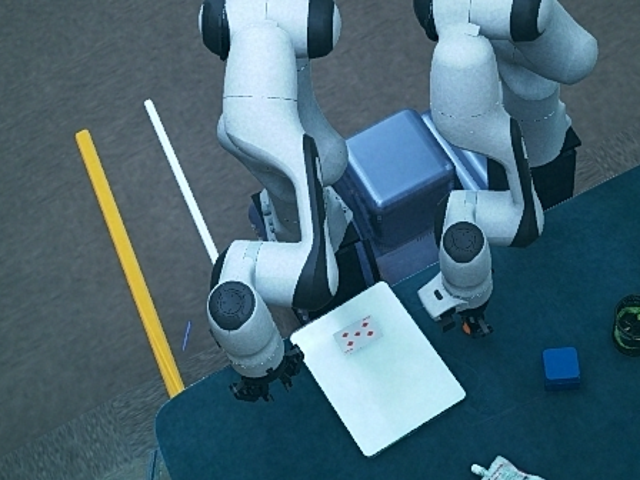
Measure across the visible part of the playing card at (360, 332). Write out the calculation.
True size ≈ 8.7 cm
Edge pixels: (338, 345), (377, 324)
Size in the image = √((377 − 338)² + (345 − 324)²) = 44 px
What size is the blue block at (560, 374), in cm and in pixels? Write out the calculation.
True size ≈ 8.0 cm
Edge pixels: (558, 348), (562, 391)
Size in the image = √((562 − 558)² + (391 − 348)²) = 43 px
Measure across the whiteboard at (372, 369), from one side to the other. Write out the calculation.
True size ≈ 23.2 cm
Edge pixels: (326, 399), (426, 335)
Size in the image = √((426 − 326)² + (399 − 335)²) = 119 px
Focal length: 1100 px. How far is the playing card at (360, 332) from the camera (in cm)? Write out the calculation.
Distance = focal length × true size ÷ size in the image = 1100 × 8.7 ÷ 44 = 217.5 cm
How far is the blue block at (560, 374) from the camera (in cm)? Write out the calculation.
Distance = focal length × true size ÷ size in the image = 1100 × 8.0 ÷ 43 = 204.7 cm
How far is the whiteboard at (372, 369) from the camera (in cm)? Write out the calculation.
Distance = focal length × true size ÷ size in the image = 1100 × 23.2 ÷ 119 = 214.5 cm
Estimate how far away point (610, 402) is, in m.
2.014
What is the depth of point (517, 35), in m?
1.676
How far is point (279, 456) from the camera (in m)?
2.075
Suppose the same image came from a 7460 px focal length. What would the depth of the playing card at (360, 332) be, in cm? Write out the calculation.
Distance = focal length × true size ÷ size in the image = 7460 × 8.7 ÷ 44 = 1475.0 cm
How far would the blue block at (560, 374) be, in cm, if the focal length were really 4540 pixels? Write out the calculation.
Distance = focal length × true size ÷ size in the image = 4540 × 8.0 ÷ 43 = 844.7 cm
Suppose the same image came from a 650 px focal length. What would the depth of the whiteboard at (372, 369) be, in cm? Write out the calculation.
Distance = focal length × true size ÷ size in the image = 650 × 23.2 ÷ 119 = 126.7 cm
